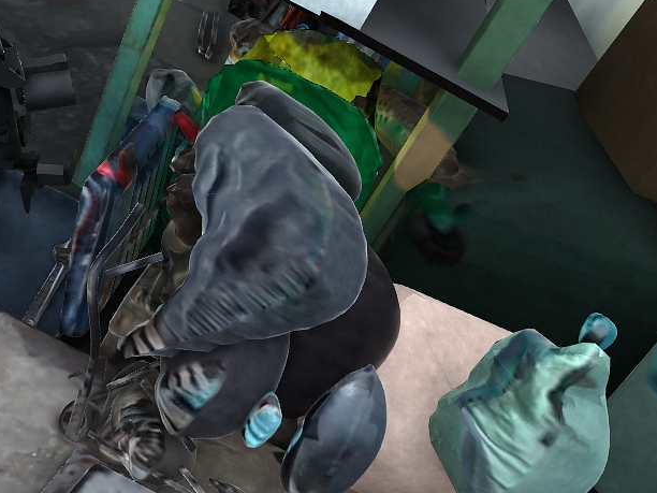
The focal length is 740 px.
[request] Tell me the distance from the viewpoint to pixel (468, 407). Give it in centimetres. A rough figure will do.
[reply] 83 centimetres
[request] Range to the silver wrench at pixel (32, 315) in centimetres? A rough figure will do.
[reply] 100 centimetres
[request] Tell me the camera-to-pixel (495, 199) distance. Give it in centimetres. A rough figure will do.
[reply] 116 centimetres
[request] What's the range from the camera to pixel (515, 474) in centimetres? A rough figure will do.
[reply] 82 centimetres
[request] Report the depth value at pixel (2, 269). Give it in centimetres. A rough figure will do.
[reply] 104 centimetres
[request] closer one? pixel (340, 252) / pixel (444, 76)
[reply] pixel (340, 252)
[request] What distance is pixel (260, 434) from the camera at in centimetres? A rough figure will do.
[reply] 76 centimetres
